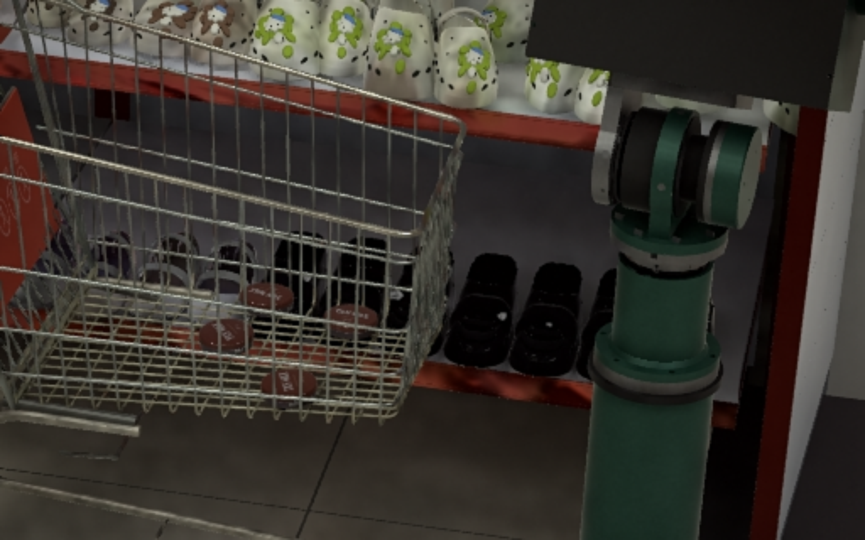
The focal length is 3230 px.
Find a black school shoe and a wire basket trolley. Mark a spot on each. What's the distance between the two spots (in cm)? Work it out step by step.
Black school shoe: at (536, 328), depth ≈ 409.6 cm
Wire basket trolley: at (31, 201), depth ≈ 390.3 cm
Gap in the image plane ≈ 63.7 cm
Depth gap = 409.6 - 390.3 = 19.3 cm
Straight-line distance = √(gap in the image plane² + depth gap²) = √(63.7² + 19.3²) = 66.6 cm
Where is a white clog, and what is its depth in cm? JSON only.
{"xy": [475, 68], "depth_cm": 392.3}
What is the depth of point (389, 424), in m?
4.678
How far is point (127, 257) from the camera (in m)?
4.280
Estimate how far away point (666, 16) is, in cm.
326.5
